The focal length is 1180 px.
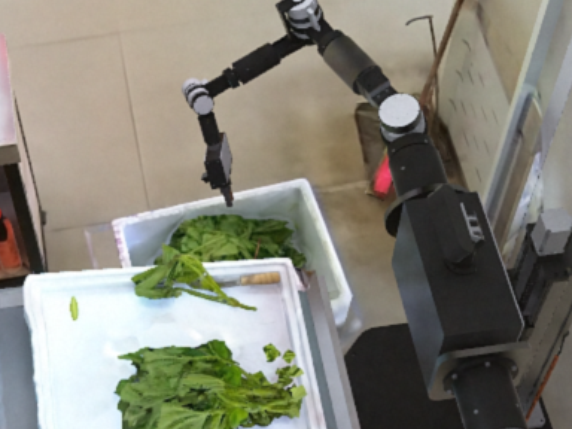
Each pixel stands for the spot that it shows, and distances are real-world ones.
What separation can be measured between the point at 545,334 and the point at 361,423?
577 millimetres

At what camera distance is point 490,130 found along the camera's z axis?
344.2 cm

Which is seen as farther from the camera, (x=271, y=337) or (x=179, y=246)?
(x=179, y=246)

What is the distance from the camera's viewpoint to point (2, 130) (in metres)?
2.928

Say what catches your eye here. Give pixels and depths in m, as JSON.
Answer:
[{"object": "green leafy stalk", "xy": [169, 270], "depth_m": 2.572}]

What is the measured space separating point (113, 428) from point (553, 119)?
132.3cm

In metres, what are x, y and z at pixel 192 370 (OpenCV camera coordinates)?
(-0.190, 0.317, 2.400)

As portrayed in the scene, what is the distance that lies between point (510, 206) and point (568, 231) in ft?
3.259

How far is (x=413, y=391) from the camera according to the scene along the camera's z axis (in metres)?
3.107

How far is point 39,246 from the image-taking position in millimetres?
3420

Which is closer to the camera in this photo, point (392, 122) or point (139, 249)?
point (392, 122)

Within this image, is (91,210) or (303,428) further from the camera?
(91,210)

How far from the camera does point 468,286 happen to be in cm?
242.1

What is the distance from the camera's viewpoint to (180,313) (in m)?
2.592

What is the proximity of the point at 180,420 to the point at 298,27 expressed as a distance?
1.092m

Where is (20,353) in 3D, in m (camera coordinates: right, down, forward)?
(-0.580, 0.304, 2.549)

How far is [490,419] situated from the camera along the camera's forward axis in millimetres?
2324

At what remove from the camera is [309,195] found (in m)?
3.467
